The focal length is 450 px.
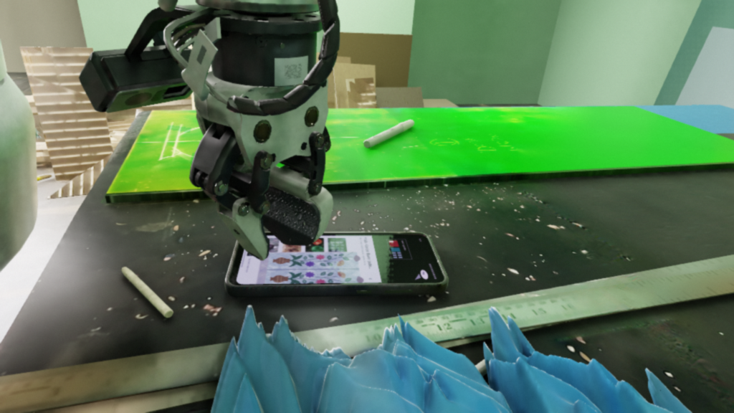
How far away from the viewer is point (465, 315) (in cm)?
31.3

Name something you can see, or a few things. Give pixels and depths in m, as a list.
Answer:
- thin off-white stick (135, 281): 0.322 m
- green panel (533, 145): 0.648 m

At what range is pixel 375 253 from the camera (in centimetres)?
36.7

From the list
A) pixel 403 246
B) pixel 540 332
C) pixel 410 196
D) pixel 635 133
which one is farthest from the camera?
pixel 635 133

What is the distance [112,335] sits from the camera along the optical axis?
283 millimetres

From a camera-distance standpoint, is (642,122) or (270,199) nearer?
(270,199)

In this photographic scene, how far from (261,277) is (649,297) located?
0.295m

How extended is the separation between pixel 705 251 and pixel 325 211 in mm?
373

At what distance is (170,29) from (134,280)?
0.663ft

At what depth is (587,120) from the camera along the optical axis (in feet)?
2.621

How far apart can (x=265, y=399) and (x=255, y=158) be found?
0.398 feet

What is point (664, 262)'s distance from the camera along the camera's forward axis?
400 mm

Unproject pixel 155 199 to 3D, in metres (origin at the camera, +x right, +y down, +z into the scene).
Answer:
(-0.210, -0.007, 0.445)

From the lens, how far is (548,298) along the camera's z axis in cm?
33.5

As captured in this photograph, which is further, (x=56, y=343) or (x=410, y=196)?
(x=410, y=196)

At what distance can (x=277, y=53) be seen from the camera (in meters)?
0.222

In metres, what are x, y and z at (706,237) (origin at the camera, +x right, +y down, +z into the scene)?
(0.340, 0.031, 0.448)

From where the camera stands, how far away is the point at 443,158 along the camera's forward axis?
1.905 feet
